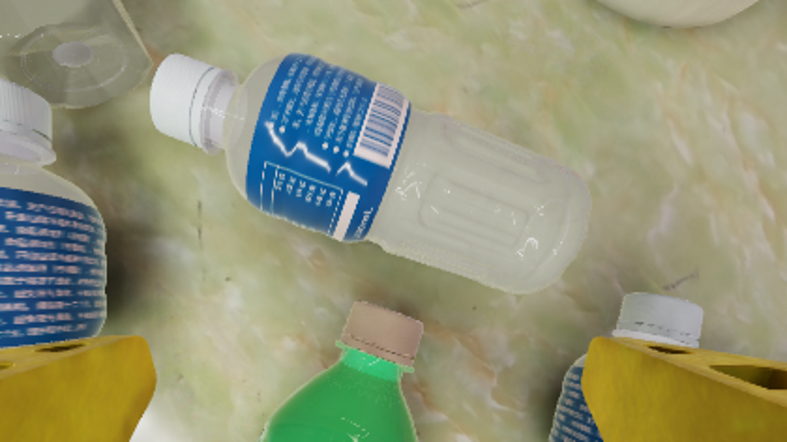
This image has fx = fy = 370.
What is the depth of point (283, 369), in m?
0.171
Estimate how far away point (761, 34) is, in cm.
25.2
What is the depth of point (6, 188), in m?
0.110
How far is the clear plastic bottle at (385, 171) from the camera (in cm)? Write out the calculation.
Actual span ≈ 14.7 cm
Opposite edges: (204, 102), (580, 246)
Span in pixels = √((580 − 204)² + (246 − 102)²) = 403 px
Depth = focal length × actual span ÷ span in pixels = 370 × 14.7 ÷ 403 = 13.5 cm
